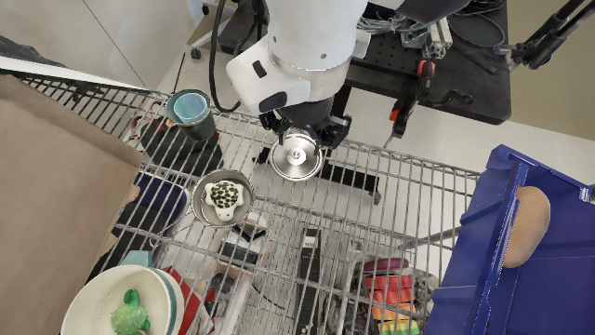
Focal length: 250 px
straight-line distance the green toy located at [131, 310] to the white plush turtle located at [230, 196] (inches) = 7.6
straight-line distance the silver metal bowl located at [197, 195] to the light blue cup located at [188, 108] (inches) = 6.3
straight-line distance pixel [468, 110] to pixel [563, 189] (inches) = 7.5
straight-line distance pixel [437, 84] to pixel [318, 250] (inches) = 23.7
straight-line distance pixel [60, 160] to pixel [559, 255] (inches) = 27.5
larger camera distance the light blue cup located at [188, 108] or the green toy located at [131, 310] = light blue cup
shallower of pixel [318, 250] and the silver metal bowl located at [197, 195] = silver metal bowl located at [197, 195]
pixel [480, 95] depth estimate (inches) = 19.6
